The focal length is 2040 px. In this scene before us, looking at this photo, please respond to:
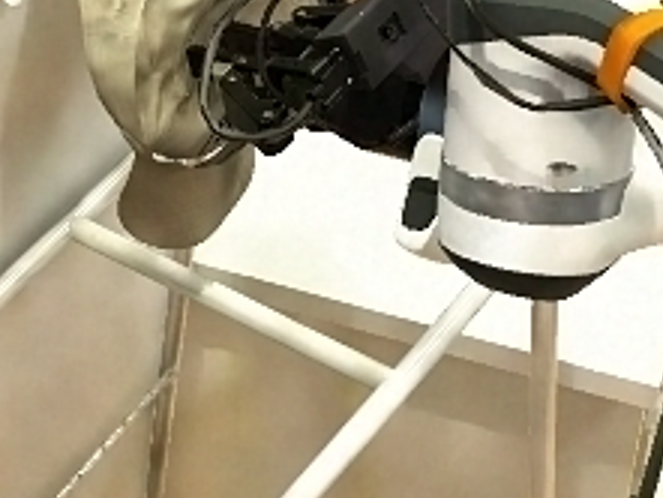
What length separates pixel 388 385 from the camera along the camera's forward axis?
1382mm

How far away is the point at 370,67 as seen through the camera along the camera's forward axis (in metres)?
1.09

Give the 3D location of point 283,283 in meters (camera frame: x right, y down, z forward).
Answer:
(-0.042, 0.030, 1.800)

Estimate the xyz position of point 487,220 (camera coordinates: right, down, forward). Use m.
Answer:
(0.077, -0.014, 1.027)

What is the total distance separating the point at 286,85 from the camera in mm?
1216

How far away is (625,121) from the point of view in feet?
3.35

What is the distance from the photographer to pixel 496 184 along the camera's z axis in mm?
1018

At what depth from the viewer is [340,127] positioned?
1191 millimetres

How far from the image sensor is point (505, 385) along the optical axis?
1890 millimetres

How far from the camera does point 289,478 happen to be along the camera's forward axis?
2.10 metres

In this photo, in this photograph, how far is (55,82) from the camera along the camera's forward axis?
1.39 metres
